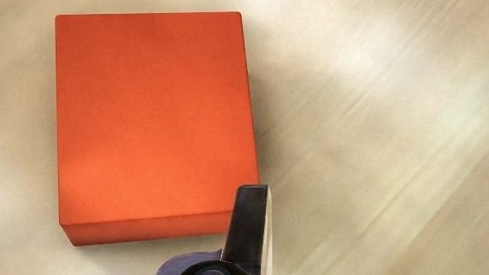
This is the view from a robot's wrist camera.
For the tool tip to get to point (35, 67), move it 14cm left, 0cm up and 12cm forward.
Only counting the approach direction, point (94, 177) is forward of the fingertip plane by 6cm.
The separation between the fingertips and the red square block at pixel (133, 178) measures 11cm.
The side offset from the fingertips to point (94, 177) works out to 10cm left.
